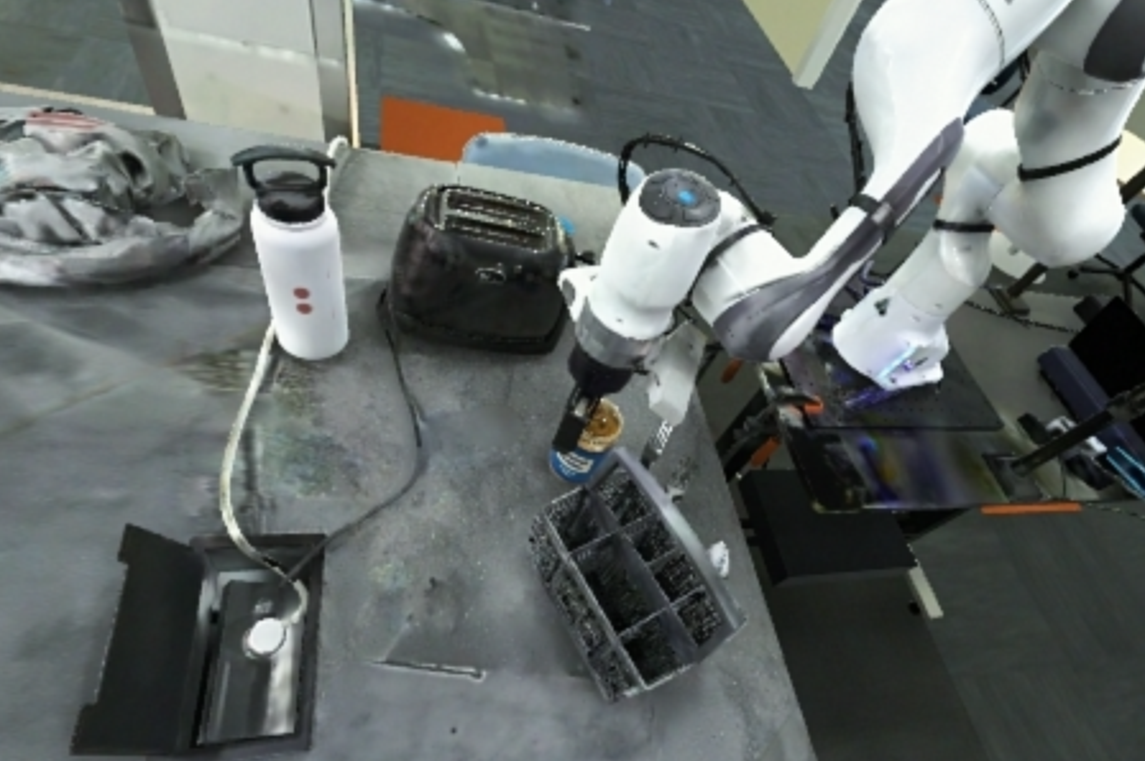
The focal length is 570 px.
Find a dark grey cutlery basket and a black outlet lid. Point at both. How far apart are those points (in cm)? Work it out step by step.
Dark grey cutlery basket: pixel (614, 550), depth ~ 67.3 cm
Black outlet lid: pixel (169, 580), depth ~ 57.4 cm
Difference across the image ~ 45.0 cm
Depth difference = 67.3 - 57.4 = 9.9 cm
Total distance = sqrt(difference across the image**2 + depth difference**2) = sqrt(45.0**2 + 9.9**2) = 46.1 cm
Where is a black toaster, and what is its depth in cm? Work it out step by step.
Position in the image: (474, 269)
Edge pixels: (471, 349), (509, 196)
Span in the image = sqrt((509 - 471)**2 + (349 - 196)**2) = 158 px
Actual span ~ 22.5 cm
Depth = focal length * actual span / span in the image = 570 * 22.5 / 158 = 81.2 cm
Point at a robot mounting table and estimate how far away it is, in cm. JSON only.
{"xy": [946, 458], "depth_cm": 103.9}
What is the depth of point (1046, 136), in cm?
66.4
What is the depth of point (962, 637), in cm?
203.8
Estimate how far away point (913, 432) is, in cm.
105.3
